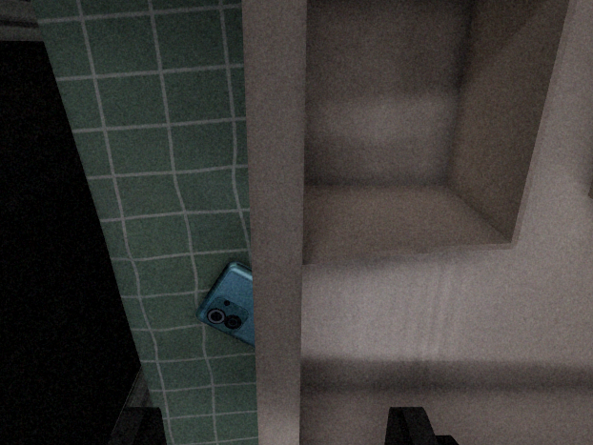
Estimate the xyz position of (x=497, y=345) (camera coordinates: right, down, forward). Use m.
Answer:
(0.076, 0.046, 0.152)

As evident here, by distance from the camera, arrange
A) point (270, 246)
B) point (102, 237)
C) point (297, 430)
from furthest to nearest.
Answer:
point (102, 237) > point (297, 430) > point (270, 246)

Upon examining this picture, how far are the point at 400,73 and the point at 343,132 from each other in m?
0.023

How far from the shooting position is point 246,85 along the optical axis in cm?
6.3

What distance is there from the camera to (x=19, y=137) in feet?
1.814

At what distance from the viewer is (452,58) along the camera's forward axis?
10.9 cm

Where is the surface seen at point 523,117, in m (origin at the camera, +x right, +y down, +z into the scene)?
(0.048, -0.022, 0.083)

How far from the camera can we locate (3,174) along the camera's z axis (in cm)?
49.5

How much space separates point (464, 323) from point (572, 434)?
0.164 ft

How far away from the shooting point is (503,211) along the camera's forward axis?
9.2 cm

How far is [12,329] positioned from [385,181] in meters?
0.443

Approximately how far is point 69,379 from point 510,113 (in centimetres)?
49.4

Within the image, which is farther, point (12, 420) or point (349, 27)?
point (12, 420)

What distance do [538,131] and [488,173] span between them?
0.067 feet

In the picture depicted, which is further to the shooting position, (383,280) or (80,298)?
(80,298)

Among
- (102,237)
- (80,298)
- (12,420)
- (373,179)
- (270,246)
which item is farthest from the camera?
(102,237)

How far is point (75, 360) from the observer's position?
1.476 feet

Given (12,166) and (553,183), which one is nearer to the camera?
(553,183)

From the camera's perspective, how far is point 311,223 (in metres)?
0.097

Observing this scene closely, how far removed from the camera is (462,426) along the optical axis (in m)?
0.144

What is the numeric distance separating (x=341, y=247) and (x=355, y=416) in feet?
0.293

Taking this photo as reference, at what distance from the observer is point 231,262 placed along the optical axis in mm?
347

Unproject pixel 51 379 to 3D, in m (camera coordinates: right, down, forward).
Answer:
(-0.257, 0.164, 0.414)
